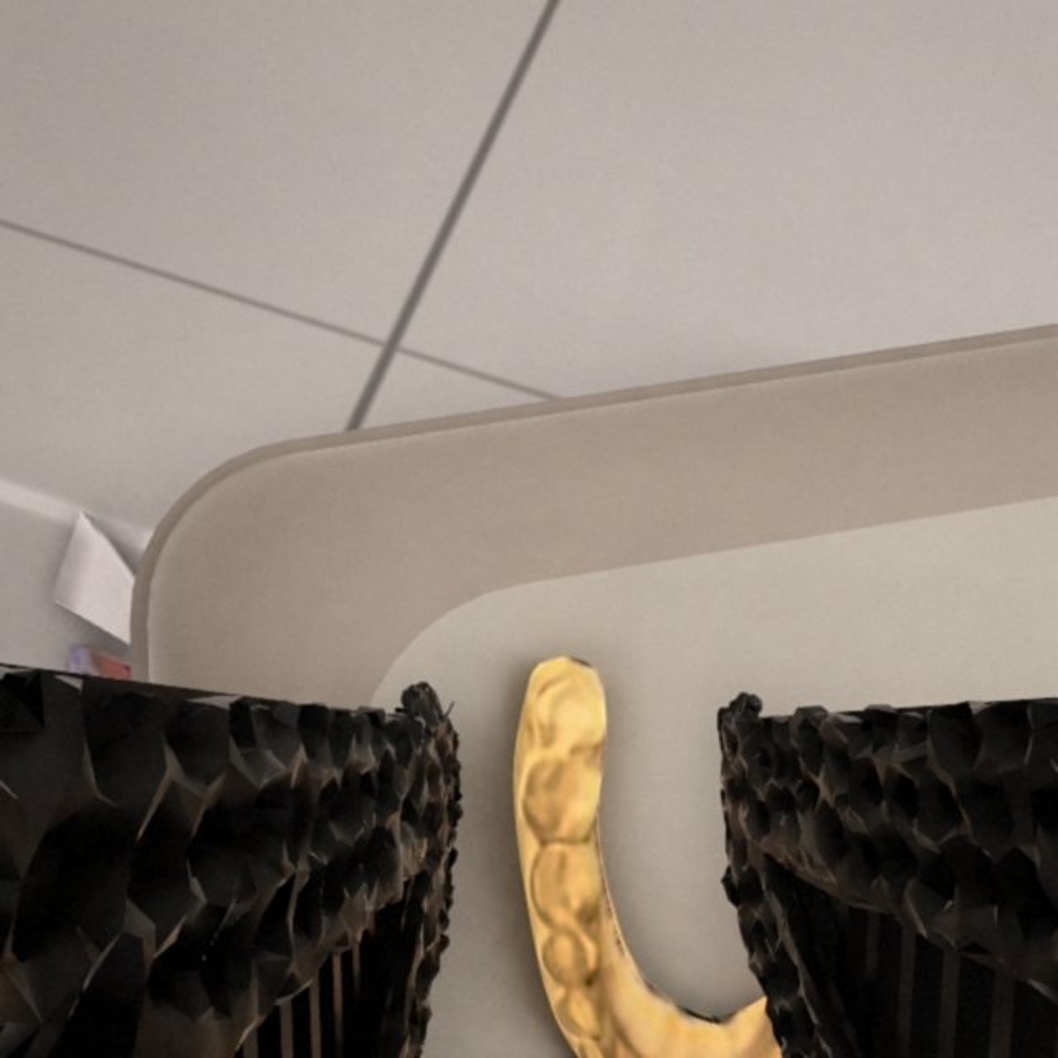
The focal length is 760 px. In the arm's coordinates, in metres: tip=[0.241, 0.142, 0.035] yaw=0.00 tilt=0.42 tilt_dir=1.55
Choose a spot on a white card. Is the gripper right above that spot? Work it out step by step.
White card: at (91, 592)
Going straight down, the gripper lands at: (571, 773)
Offset right in the picture ≈ -0.148 m
Offset up in the picture ≈ 0.056 m
Picture right, in the arm's axes = (cos(yaw), sin(yaw)) = (cos(0.00), sin(0.00)) = (1.000, 0.000)
Picture up, in the arm's axes = (-sin(yaw), cos(yaw)) = (0.000, 1.000)
Move = offset right × picture right + offset up × picture up = -0.148 × (1.000, 0.000) + 0.056 × (0.000, 1.000) = (-0.148, 0.056) m
Goal = tip + move = (0.241, 0.142) + (-0.148, 0.056) = (0.093, 0.198) m
Distance to move = √((-0.148)² + 0.056²) = 0.158 m
Lined up (within 0.02 m)? 0.158 ≥ 0.02, so no
